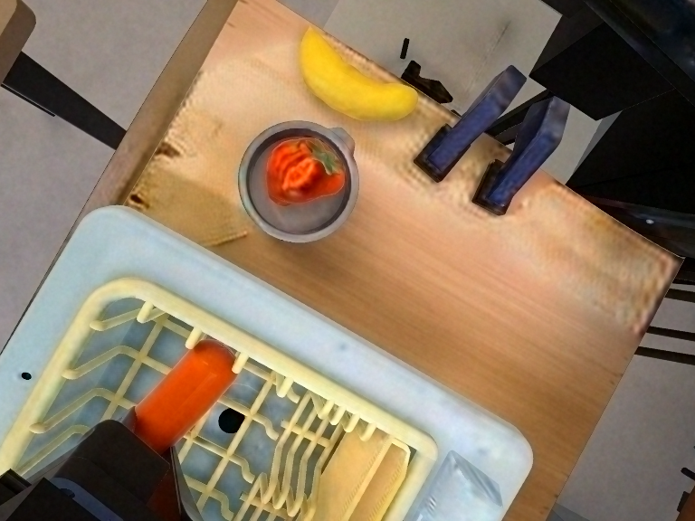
> Of the yellow dish rack near (376, 488) and the yellow banana near (316, 66), which is a longer way from the camera?
Depth comparison of the yellow dish rack near (376, 488) and the yellow banana near (316, 66): the farther is the yellow banana.
> Nearer to camera: the spot at (341, 328), or the spot at (692, 52)?
Depth-wise, of the spot at (341, 328) and the spot at (692, 52), the nearer is the spot at (341, 328).
> Is the spot at (348, 501) less than 120 mm from the camera? Yes or no?
no
> How far is the spot at (63, 274) from me, looking through this camera? Answer in mm.
The depth at the spot at (63, 274) is 167 mm.
